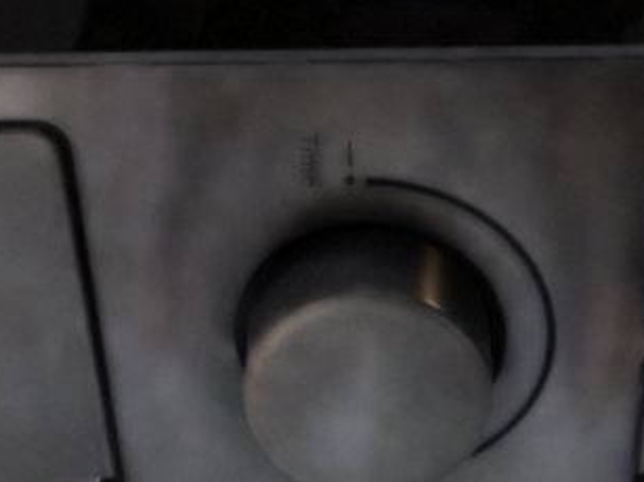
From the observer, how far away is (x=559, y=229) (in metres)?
0.135

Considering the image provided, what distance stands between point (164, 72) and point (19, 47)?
16mm

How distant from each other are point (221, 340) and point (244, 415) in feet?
0.040

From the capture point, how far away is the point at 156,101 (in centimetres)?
13.0

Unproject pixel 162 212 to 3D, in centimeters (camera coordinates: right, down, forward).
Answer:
(-1.9, -0.3, 13.8)

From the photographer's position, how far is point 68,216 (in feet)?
0.455

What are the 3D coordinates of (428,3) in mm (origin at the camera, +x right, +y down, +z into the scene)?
(11, -25, 122)

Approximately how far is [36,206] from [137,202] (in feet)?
0.040

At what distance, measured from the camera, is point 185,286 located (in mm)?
143

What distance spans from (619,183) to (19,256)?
7.1 cm

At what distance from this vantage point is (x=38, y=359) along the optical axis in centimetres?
15.0

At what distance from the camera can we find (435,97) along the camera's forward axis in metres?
0.128

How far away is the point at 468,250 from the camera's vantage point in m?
0.138

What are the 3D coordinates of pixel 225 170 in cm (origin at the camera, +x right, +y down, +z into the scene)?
(-1.1, -0.8, 13.4)

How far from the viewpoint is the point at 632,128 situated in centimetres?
12.8

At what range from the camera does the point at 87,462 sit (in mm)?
159
